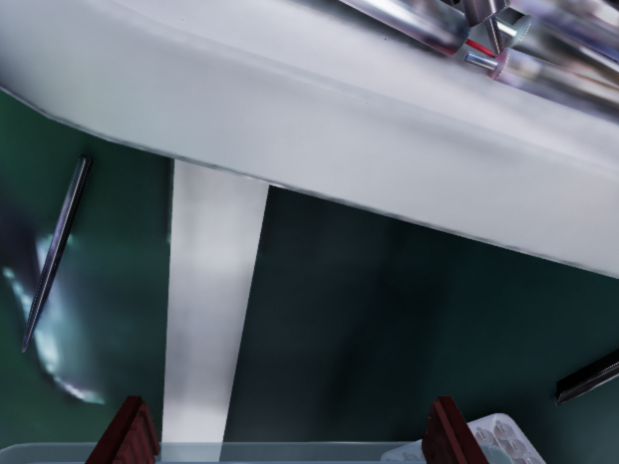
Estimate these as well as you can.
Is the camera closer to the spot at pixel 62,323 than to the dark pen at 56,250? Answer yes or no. no
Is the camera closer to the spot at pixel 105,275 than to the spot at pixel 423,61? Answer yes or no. no
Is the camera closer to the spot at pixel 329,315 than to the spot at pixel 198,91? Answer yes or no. no
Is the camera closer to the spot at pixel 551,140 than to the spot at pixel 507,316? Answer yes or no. yes
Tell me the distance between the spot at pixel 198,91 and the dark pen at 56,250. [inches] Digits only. 5.6
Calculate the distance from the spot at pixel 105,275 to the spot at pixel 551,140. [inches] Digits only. 7.0
